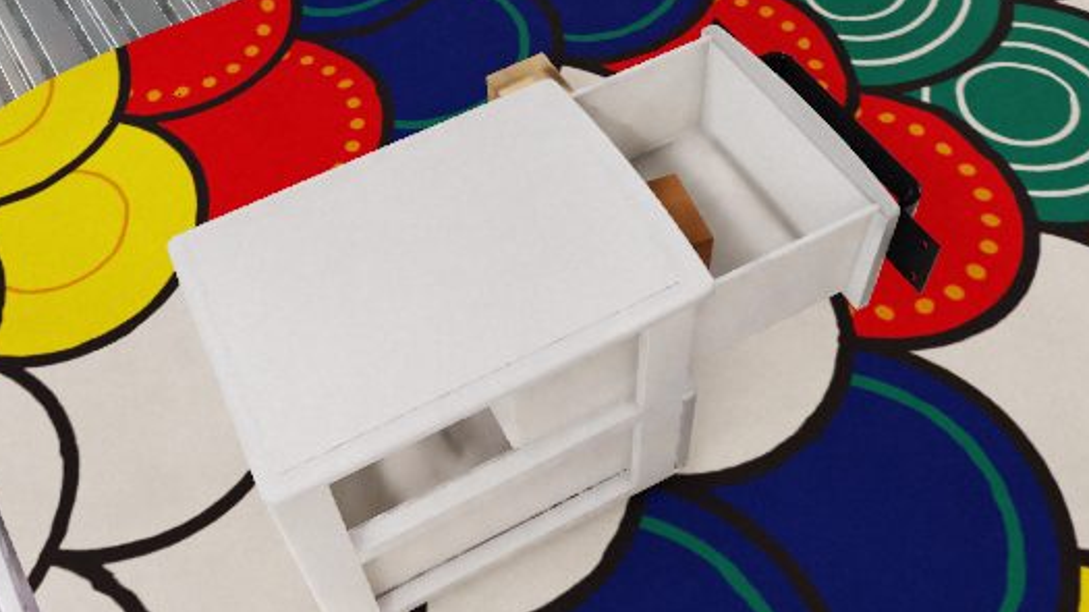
Please check if the white drawer cabinet at column 507, row 264's width goes beyond 0.3 metres.
Answer:
No
How far does the white drawer cabinet at column 507, row 264 lie from the point of view of this shot?
Answer:
0.558 metres
